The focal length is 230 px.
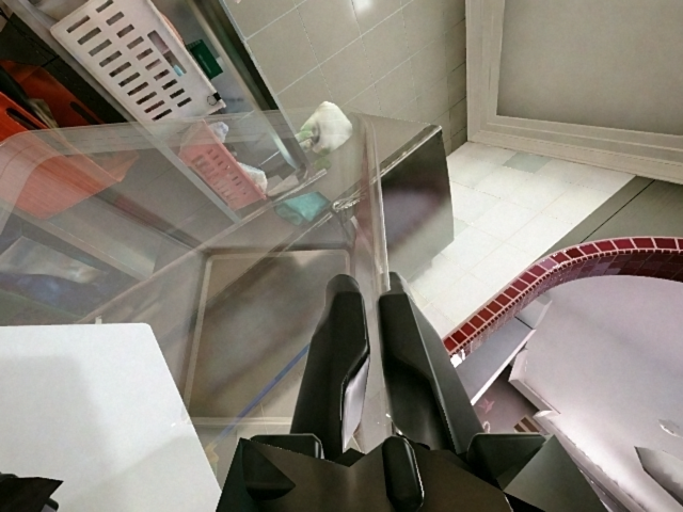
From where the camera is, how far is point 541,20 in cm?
110.4

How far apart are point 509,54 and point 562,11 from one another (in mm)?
267

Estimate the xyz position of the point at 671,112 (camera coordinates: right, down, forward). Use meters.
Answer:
(1.387, -0.603, 0.963)

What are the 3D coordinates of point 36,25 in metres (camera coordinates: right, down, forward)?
(-0.595, -0.452, 0.448)

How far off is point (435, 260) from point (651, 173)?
104.0 cm

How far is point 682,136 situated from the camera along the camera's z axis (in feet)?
3.212

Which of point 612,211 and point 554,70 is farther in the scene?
point 554,70

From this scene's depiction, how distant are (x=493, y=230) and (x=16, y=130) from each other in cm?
168.9

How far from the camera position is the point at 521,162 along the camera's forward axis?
1439 mm

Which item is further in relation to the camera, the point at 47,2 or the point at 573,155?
the point at 573,155

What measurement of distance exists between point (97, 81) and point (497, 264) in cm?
150.7

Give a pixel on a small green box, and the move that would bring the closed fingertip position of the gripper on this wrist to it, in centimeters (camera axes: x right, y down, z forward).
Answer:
(196, 51), offset (-42.1, -59.3, 54.5)

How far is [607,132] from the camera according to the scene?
1159 mm

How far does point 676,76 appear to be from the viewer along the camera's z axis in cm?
90.0

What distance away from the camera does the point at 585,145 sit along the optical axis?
126.0cm

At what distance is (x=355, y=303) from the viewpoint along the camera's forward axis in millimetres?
67

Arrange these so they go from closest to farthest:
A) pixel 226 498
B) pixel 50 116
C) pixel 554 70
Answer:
1. pixel 226 498
2. pixel 50 116
3. pixel 554 70

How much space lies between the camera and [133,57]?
1.634 ft

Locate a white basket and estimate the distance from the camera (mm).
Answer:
(142, 18), 475 mm
